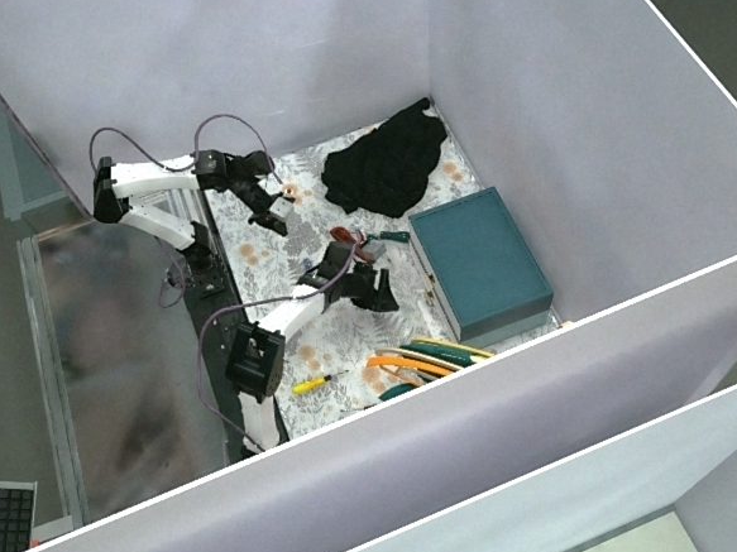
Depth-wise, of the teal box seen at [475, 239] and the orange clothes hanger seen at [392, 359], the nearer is the orange clothes hanger.
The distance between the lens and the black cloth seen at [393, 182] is 6.7 feet.
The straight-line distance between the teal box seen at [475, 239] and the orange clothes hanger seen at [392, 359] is 1.9 feet.
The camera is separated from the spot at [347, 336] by 6.1 feet.
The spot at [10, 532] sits 4.2 feet from the camera.
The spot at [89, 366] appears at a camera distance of 6.2 feet.
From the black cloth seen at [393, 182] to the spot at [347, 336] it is 1.5 feet.
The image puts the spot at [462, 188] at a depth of 6.7 feet.
